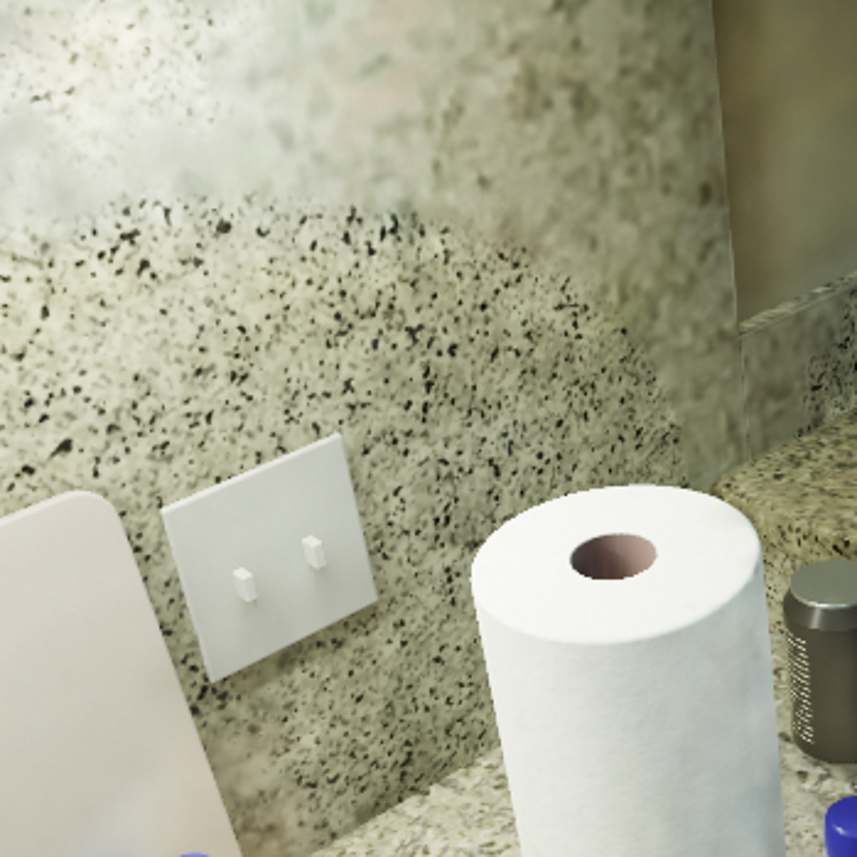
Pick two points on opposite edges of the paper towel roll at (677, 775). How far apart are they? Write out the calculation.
Physical size ≈ 12.5 cm
Edge pixels: (511, 799), (778, 761)
Apparent size = sqrt((778 - 511)^2 + (799 - 761)^2) = 270 px
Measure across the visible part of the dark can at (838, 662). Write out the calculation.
Physical size ≈ 13.0 cm
Edge pixels: (834, 559), (843, 766)
Apparent size = sqrt((843 - 834)^2 + (766 - 559)^2) = 207 px
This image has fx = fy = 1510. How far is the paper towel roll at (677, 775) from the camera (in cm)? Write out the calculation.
Depth = focal length * physical size / apparent size = 1510 * 12.5 / 270 = 69.9 cm
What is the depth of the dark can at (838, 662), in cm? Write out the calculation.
Depth = focal length * physical size / apparent size = 1510 * 13.0 / 207 = 94.8 cm
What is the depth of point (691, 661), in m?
0.636
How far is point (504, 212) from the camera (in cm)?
90.4
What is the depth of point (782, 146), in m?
1.054
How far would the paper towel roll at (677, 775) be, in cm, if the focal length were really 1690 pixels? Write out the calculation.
Depth = focal length * physical size / apparent size = 1690 * 12.5 / 270 = 78.2 cm
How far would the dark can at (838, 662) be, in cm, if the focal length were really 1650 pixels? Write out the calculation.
Depth = focal length * physical size / apparent size = 1650 * 13.0 / 207 = 103.6 cm
